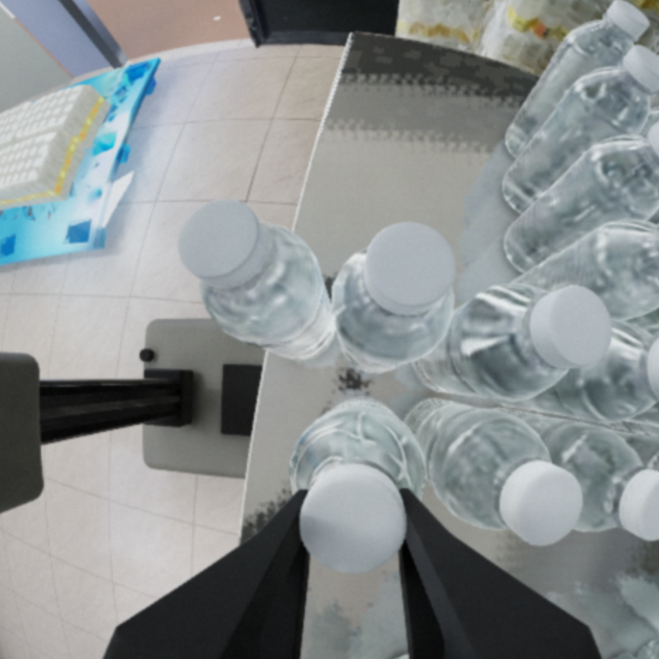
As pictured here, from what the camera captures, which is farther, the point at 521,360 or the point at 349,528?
the point at 521,360

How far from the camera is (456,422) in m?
0.168

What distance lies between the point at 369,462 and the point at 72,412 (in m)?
0.611

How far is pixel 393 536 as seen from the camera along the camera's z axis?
0.273 feet

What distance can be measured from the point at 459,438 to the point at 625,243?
131mm

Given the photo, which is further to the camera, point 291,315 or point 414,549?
point 291,315

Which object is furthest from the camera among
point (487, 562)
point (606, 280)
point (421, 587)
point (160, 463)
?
point (160, 463)

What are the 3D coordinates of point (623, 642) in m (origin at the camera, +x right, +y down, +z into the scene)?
(0.381, 0.377, 0.246)

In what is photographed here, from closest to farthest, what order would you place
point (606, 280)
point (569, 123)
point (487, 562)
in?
1. point (487, 562)
2. point (606, 280)
3. point (569, 123)

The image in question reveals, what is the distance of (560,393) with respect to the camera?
17.1cm

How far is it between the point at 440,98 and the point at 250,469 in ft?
1.411

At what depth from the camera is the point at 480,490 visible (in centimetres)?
12.7

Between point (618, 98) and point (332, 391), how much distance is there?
31.2 cm

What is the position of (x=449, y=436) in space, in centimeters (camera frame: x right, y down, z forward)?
(5.5, 4.8, 16.0)

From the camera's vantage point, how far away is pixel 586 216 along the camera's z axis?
19.5 centimetres

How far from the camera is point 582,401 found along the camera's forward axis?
155 mm

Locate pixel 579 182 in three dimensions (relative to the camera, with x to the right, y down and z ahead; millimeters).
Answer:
(149, -99, 187)

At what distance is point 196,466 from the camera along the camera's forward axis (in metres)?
1.005

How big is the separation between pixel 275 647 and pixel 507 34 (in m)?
1.137

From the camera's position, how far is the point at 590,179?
0.175 metres

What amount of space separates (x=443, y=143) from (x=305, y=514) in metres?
0.374

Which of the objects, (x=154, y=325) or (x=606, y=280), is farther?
(x=154, y=325)

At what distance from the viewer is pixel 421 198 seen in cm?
33.7
